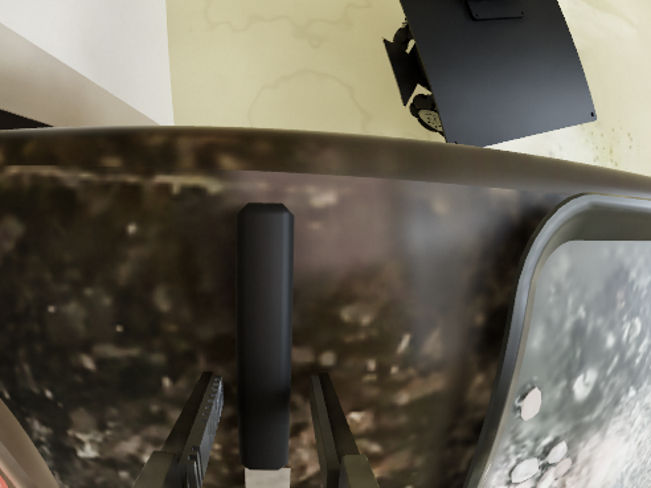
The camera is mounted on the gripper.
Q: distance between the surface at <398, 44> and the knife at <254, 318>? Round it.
1.03 metres
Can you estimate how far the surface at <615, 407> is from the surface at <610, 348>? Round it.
0.04 metres
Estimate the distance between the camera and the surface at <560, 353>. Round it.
0.15 metres
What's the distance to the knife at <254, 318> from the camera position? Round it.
0.12 metres
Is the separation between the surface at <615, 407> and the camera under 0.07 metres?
No
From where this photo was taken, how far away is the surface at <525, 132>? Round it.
0.80 metres
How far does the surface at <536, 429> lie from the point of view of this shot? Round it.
0.15 metres
